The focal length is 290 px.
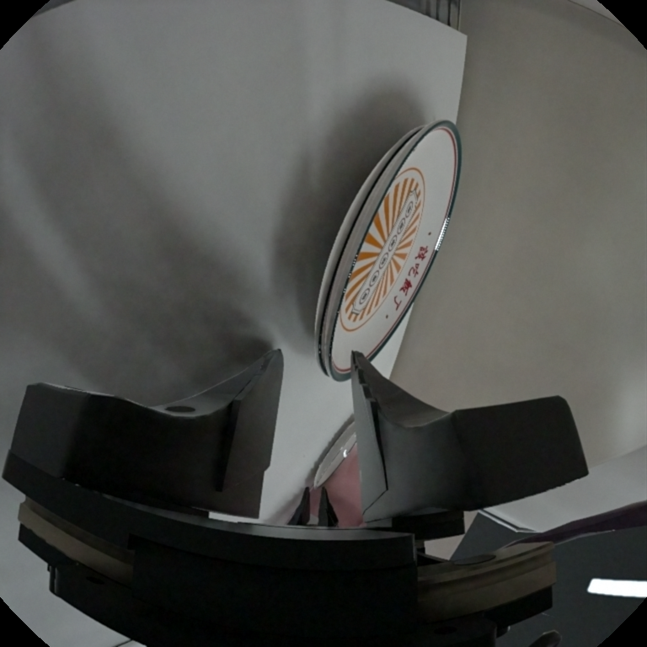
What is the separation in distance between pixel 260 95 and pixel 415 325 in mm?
478

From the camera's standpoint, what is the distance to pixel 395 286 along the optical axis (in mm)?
231

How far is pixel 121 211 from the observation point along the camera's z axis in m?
0.054

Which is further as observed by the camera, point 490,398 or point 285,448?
point 490,398

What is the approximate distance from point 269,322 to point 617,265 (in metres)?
0.354

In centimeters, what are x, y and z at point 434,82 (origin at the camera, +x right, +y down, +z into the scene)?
(7.5, -16.4, 14.0)

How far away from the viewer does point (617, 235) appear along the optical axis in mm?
179

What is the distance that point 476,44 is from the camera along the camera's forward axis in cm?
15.1

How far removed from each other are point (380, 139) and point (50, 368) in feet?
0.545

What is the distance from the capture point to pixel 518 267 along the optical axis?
11.67 inches

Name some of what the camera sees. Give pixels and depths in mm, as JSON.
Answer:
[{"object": "white plate", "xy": [400, 200], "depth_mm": 150}]

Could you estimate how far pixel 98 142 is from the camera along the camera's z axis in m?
0.040

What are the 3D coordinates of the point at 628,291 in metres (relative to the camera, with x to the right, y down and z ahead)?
(0.346, -0.036, 0.199)

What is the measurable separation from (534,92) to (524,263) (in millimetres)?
197

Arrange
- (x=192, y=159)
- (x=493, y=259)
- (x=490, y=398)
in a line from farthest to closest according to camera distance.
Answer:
1. (x=490, y=398)
2. (x=493, y=259)
3. (x=192, y=159)

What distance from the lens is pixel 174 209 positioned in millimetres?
66

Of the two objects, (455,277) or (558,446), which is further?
(455,277)

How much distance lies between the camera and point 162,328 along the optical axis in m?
0.082
